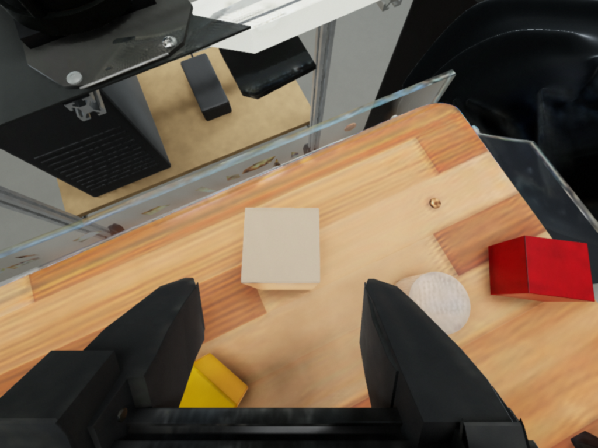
- farthest of the red cube seen at (542, 276) and pixel (414, 151): pixel (414, 151)
- depth reading for pixel (256, 210) (meters): 0.113
- est. distance pixel (216, 203) to the red cube seen at (542, 276) (meters): 0.178
- pixel (570, 445) z-depth (meters): 0.145
- measured depth of pixel (529, 232) (meters): 0.174
- camera-nearest of pixel (216, 203) and pixel (244, 377): pixel (244, 377)
- pixel (256, 210) to pixel (570, 445) straight line (meters): 0.196
